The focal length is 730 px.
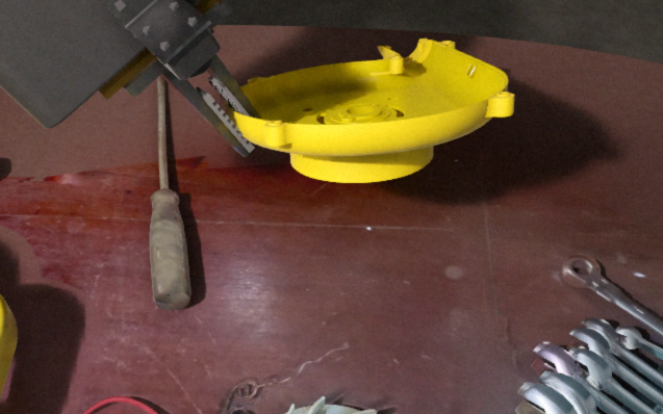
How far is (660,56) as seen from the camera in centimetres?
189.0

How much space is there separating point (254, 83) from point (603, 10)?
1.79 metres

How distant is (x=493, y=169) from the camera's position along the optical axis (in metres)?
0.58

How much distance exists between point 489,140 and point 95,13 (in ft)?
1.18

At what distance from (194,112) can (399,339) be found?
10.02 inches

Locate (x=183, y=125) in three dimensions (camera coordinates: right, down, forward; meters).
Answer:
(-0.118, -0.065, 0.585)

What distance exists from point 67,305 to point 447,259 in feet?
0.85

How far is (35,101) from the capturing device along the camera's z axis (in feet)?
1.07

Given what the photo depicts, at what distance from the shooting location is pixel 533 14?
196.7 centimetres

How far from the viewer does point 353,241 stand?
0.52 meters

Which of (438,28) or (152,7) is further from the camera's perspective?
(438,28)

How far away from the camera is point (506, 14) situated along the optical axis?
6.427 ft

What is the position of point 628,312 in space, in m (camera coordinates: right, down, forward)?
(0.196, 0.070, 0.486)

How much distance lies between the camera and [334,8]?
6.302 ft

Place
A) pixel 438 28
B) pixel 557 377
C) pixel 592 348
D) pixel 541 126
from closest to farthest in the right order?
pixel 557 377, pixel 592 348, pixel 541 126, pixel 438 28

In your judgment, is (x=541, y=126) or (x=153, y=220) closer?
(x=153, y=220)

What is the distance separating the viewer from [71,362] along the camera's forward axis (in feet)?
1.47
